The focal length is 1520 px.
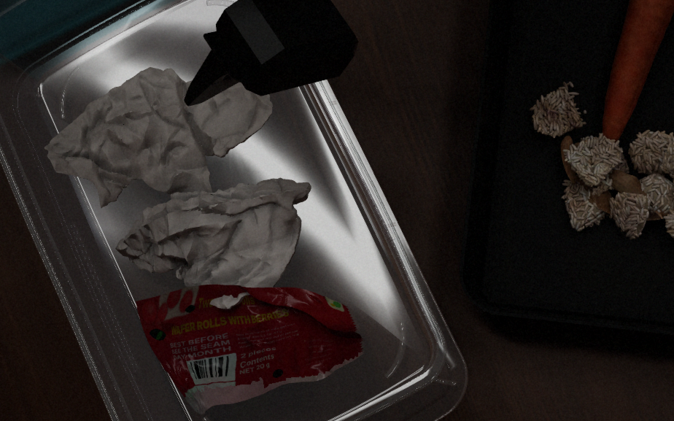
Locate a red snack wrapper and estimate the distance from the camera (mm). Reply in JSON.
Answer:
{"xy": [288, 346], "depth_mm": 894}

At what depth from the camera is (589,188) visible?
36.02 inches

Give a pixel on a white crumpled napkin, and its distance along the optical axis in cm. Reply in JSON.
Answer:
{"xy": [228, 233], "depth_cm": 91.7}

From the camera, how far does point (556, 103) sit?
930 mm

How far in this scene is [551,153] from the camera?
0.93 meters

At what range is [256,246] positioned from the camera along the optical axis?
36.36 inches

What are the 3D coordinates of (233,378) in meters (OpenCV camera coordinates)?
(-0.062, 0.100, 0.909)

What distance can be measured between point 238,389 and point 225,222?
9.9cm

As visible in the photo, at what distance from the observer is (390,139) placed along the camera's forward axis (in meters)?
0.95

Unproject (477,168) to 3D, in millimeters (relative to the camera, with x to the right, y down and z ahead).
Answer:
(83, -25, 900)

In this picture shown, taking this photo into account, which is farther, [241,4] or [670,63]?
[670,63]

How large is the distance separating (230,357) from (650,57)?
310 mm

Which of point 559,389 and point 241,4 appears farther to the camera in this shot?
point 559,389

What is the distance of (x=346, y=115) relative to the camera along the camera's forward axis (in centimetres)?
96.0

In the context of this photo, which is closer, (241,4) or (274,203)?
(241,4)

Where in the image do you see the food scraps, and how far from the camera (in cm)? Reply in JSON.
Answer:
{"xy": [642, 152], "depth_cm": 91.0}

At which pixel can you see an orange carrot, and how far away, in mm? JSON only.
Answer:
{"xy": [633, 66], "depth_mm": 911}

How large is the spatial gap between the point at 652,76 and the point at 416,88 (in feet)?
0.48

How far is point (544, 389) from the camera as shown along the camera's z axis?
91.1cm

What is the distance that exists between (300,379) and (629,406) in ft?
0.65

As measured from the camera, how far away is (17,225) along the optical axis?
984 mm
